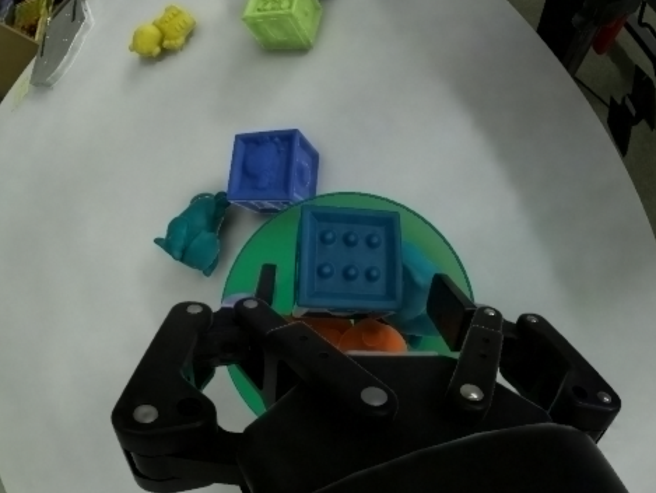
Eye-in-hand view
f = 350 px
Estimate the camera's range to the light green cube at (x=280, y=11).
About 0.257 meters.
Estimate the camera's range to the dark blue cube at (x=328, y=278).
About 0.174 meters.
Estimate the camera's range to the point at (x=432, y=126).
About 0.268 meters.
Estimate the camera's range to the point at (x=294, y=3).
About 0.255 meters.
Estimate the camera's range to the teal toy at (x=190, y=235).
About 0.271 meters.
Estimate the camera's range to the point at (x=337, y=425).
About 0.070 meters.
Please identify which of the point at (x=253, y=118) and the point at (x=646, y=329) is nearest the camera.
The point at (x=646, y=329), it seems.
